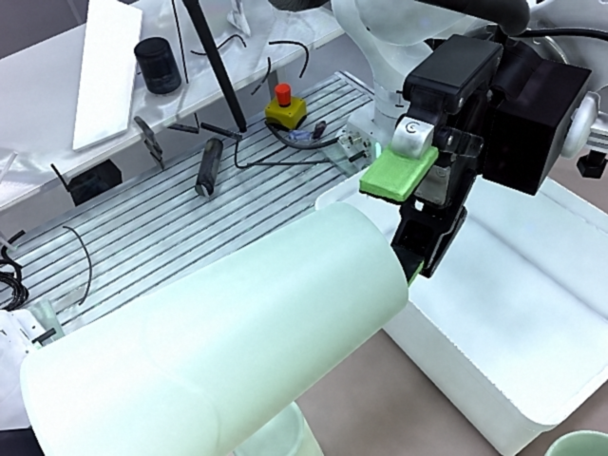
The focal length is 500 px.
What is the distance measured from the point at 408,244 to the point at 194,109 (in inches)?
33.99

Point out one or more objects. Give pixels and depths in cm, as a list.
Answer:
- green cup (283, 297): 21.1 cm
- black cylinder (157, 48): 105.3 cm
- flat white rectangle (113, 23): 134.6 cm
- stop switch (282, 108): 112.8 cm

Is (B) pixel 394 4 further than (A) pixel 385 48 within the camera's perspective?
No

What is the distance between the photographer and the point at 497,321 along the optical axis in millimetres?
643

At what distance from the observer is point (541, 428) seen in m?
0.437

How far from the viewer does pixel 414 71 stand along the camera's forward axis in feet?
0.773

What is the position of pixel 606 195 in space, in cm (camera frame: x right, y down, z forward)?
(46.3, -5.0, 76.0)

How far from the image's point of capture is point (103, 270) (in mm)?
949

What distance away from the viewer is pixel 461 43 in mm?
255

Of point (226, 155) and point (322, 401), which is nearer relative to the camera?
point (322, 401)

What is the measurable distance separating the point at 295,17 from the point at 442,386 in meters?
1.031

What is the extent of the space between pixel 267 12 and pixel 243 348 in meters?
1.277

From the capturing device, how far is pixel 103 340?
0.655 feet

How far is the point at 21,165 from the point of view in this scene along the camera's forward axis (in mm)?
1009

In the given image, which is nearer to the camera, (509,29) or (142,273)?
(509,29)

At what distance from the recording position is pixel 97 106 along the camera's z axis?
1101 millimetres

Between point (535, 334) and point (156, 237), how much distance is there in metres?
0.699

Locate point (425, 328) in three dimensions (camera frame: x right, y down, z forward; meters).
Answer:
(0.127, 0.105, 0.522)
